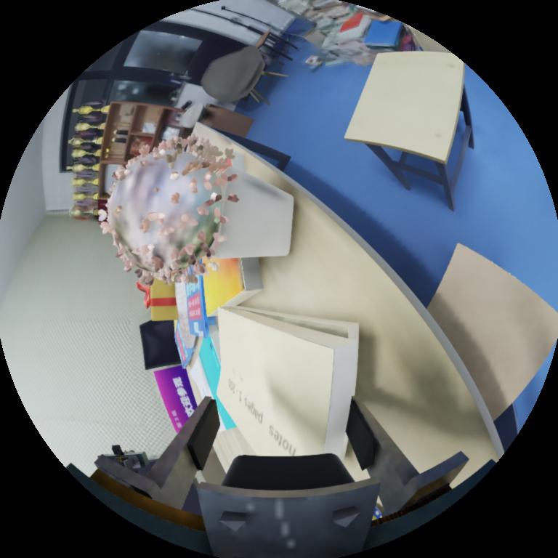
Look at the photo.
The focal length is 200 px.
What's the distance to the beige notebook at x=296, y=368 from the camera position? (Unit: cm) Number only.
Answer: 10.7
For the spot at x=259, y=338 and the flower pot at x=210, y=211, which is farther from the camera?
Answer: spot at x=259, y=338
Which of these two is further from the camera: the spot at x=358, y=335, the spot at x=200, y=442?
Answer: spot at x=358, y=335
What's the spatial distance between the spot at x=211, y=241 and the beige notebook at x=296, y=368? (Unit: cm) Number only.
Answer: 10.0
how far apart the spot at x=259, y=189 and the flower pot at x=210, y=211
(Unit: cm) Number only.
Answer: 5.6
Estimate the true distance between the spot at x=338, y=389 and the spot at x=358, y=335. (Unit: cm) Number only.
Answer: 5.0
